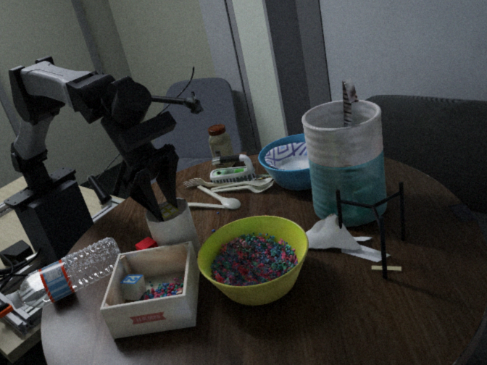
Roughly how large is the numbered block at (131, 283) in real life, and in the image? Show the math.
Actual size ≈ 4.4 cm
Edges: (130, 274), (135, 299)
Size in pixels = √((135 - 130)² + (299 - 274)²) = 25 px
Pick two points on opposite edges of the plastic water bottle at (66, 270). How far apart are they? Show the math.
Actual size ≈ 6.5 cm
Edges: (61, 258), (77, 291)
Size in pixels = √((77 - 61)² + (291 - 258)²) = 37 px
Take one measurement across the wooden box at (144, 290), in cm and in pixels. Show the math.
Actual size ≈ 15.1 cm
Edges: (104, 297), (199, 282)
Size in pixels = √((199 - 104)² + (297 - 282)²) = 96 px
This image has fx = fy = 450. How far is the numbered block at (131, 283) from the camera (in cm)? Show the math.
Distance from the camera = focal length · actual size / size in pixels = 450 · 4.4 / 25 = 79.2 cm
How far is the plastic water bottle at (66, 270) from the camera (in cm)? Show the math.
Distance from the camera = focal length · actual size / size in pixels = 450 · 6.5 / 37 = 79.1 cm
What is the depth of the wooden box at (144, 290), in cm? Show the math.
Distance from the camera = focal length · actual size / size in pixels = 450 · 15.1 / 96 = 70.8 cm
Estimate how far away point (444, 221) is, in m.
0.752
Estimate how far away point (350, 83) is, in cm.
64.3
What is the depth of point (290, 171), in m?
0.890
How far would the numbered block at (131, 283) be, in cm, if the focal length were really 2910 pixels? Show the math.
Distance from the camera = focal length · actual size / size in pixels = 2910 · 4.4 / 25 = 512.2 cm
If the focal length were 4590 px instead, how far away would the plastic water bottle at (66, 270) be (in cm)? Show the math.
Distance from the camera = focal length · actual size / size in pixels = 4590 · 6.5 / 37 = 806.4 cm
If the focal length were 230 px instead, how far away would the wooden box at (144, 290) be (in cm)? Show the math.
Distance from the camera = focal length · actual size / size in pixels = 230 · 15.1 / 96 = 36.2 cm
